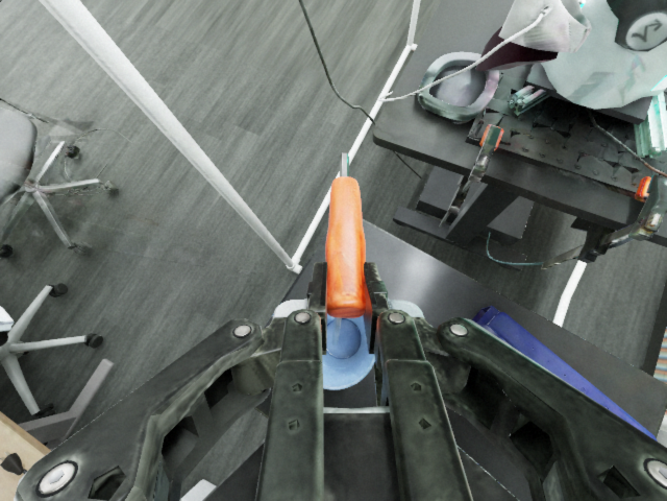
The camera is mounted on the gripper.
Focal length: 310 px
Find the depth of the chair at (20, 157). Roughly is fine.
1.2 m
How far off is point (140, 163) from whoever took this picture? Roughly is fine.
1.7 m
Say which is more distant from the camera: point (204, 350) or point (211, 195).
point (211, 195)
